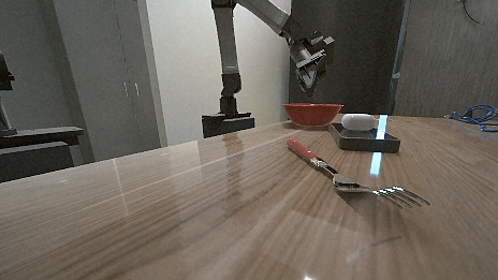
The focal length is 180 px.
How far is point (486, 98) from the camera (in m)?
1.440
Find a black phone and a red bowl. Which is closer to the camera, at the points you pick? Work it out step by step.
Black phone: at (382, 138), depth: about 23.6 cm
Red bowl: at (297, 111), depth: about 42.6 cm
Comparison: 23.6 < 42.6
Answer: black phone
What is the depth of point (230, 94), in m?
0.613
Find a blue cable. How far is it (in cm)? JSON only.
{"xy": [482, 119], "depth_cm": 52.1}
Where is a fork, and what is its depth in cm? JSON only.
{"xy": [345, 187], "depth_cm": 14.0}
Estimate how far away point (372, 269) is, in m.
0.075
